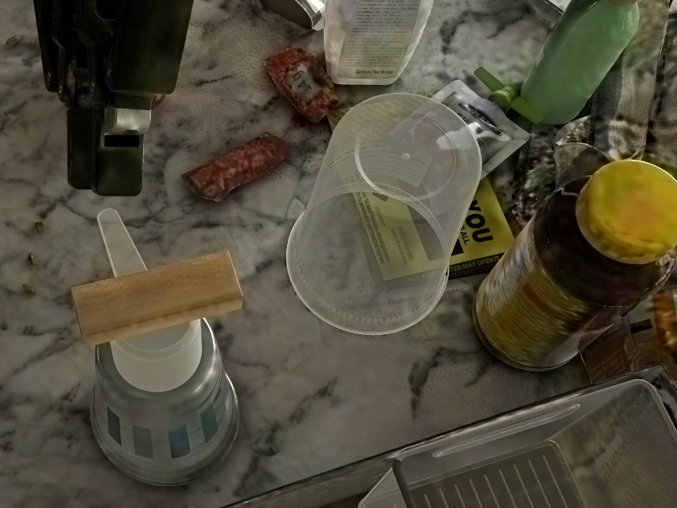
1. Tell which is farther away: the white bottle at (381, 16) or the yellow lidded jar at (549, 273).
the white bottle
2. Which has the lower depth value, the translucent plastic container at (417, 201) or the green bottle at (604, 35)?
the translucent plastic container
3. How much jaw opening does the translucent plastic container at (417, 201) require? Roughly is fine. Say it as you would aloud.
nine centimetres
4. Estimate how far the white bottle at (381, 16) lies from the yellow lidded jar at (549, 273) in the physical scene. Roughly is fine. Say it as you would aloud.
twenty-three centimetres
